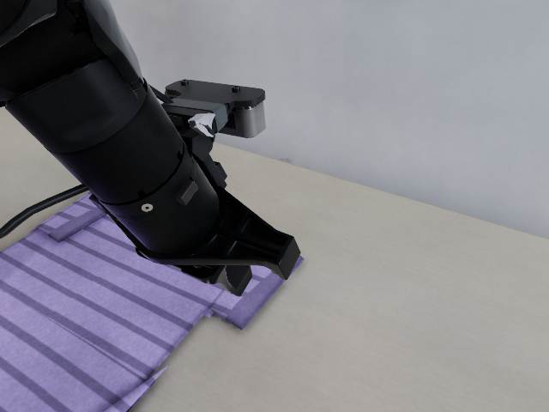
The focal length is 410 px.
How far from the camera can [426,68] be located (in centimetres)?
47.9

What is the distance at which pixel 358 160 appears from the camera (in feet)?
1.91

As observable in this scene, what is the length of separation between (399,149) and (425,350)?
0.882ft

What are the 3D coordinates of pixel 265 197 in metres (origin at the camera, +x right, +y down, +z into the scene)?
(-0.012, -0.011, 0.559)

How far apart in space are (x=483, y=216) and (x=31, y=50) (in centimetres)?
53.7

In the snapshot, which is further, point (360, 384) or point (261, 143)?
point (261, 143)

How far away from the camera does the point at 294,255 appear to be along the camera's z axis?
24.2 centimetres

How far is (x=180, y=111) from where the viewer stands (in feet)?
0.82

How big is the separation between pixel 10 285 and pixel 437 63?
0.51m

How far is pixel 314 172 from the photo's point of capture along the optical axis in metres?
0.62

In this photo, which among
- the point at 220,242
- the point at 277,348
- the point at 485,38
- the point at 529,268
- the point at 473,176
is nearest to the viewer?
the point at 220,242

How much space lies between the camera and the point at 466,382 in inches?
13.82

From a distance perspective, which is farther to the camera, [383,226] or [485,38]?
[383,226]

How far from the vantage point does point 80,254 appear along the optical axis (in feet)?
1.47

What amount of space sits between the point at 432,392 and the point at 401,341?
0.05 metres

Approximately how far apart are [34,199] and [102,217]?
108 mm

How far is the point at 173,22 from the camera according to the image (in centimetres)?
60.5

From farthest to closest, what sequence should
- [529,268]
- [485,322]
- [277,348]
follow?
[529,268] → [485,322] → [277,348]

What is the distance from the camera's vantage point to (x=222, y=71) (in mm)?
610

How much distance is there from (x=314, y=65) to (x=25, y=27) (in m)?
0.45

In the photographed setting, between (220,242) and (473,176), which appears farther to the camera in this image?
(473,176)

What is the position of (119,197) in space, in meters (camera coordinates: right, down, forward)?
(-0.078, -0.004, 0.209)

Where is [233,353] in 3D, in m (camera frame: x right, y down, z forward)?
(-0.036, 0.130, 0.364)
